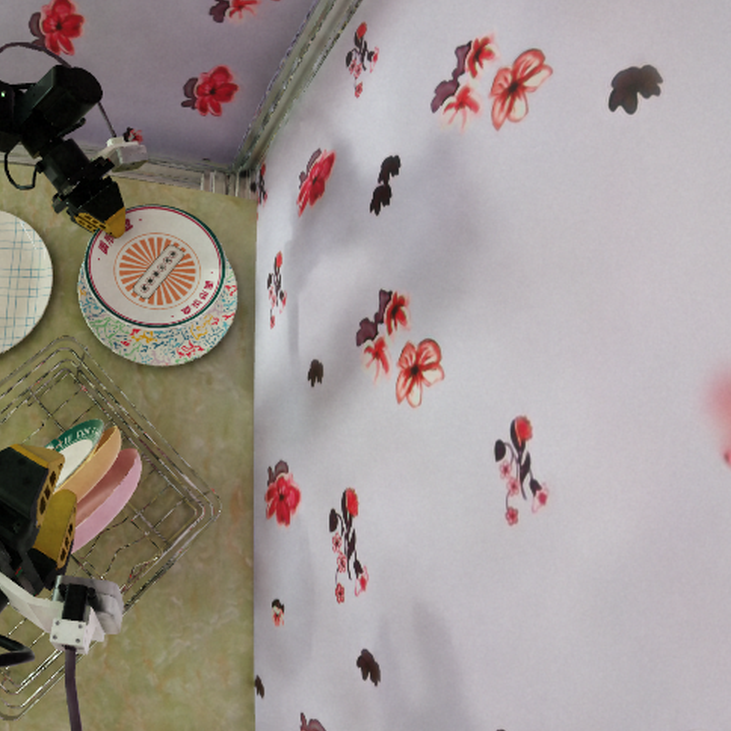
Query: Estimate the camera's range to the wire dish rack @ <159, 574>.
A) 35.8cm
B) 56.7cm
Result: B) 56.7cm
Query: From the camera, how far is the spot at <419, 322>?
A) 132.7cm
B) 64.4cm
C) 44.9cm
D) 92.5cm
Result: C) 44.9cm
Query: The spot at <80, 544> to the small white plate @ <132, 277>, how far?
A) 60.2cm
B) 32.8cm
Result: B) 32.8cm
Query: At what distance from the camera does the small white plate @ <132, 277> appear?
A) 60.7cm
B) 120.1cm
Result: A) 60.7cm
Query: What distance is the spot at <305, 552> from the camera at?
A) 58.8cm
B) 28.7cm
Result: A) 58.8cm
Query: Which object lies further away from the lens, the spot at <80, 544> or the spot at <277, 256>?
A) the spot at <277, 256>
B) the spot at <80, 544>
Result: A) the spot at <277, 256>
